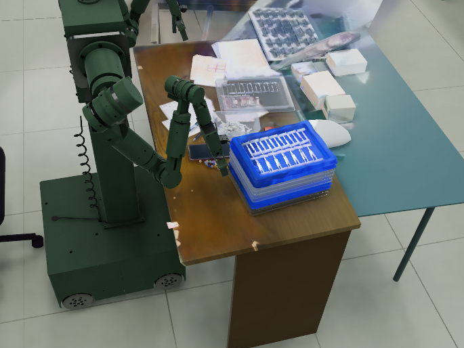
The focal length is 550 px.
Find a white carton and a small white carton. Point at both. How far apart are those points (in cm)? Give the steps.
White carton: pixel (322, 80), depth ≈ 238.5 cm
Small white carton: pixel (345, 105), depth ≈ 226.7 cm
Difference in the image plane ≈ 15.4 cm
Depth difference = 238.5 − 226.7 = 11.8 cm
Distance = √(difference in the image plane² + depth difference²) = √(15.4² + 11.8²) = 19.4 cm
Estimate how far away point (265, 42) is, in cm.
265.0
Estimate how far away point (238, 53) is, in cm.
256.9
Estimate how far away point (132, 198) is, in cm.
234.2
